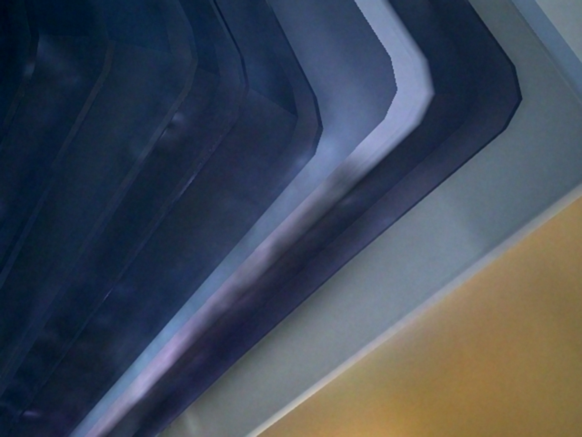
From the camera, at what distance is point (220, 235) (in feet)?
0.909

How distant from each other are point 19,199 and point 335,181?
0.330 feet

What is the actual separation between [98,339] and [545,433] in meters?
0.187

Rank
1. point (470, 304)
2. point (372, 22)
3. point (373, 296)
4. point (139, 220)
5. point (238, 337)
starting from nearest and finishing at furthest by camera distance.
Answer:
point (372, 22) < point (373, 296) < point (139, 220) < point (238, 337) < point (470, 304)

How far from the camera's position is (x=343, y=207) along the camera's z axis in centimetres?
24.4

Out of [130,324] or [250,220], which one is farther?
[130,324]

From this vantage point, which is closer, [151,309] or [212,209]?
[212,209]

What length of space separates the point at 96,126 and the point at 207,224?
0.060 meters

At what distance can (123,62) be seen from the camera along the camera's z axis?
0.213m

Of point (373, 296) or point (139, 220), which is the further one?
point (139, 220)

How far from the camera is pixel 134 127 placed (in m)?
0.233

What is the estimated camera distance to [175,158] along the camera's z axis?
0.256 meters

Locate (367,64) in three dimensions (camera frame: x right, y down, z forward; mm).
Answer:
(22, -44, 227)

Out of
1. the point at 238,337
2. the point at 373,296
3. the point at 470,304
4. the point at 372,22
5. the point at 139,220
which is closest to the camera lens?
the point at 372,22

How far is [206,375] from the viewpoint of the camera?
33.0 centimetres

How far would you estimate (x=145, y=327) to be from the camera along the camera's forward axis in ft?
1.057

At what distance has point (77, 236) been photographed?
10.62 inches

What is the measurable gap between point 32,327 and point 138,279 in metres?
0.048

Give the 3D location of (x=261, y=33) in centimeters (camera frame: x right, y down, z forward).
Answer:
(-0.9, -5.8, 24.7)

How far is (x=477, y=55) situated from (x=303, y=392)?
14.0cm

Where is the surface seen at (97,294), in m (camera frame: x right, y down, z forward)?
(-0.075, 0.029, 0.308)

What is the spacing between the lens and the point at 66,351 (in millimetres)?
341

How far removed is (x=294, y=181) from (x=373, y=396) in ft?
0.560
